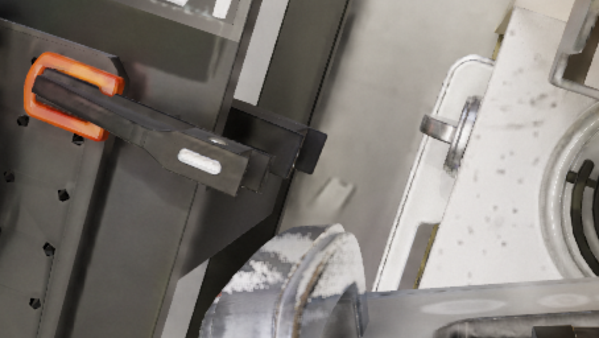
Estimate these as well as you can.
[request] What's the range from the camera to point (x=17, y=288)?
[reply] 42.7 centimetres
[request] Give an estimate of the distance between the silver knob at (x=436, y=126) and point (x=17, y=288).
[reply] 26.1 centimetres
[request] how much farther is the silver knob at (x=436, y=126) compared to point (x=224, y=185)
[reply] 20.0 centimetres
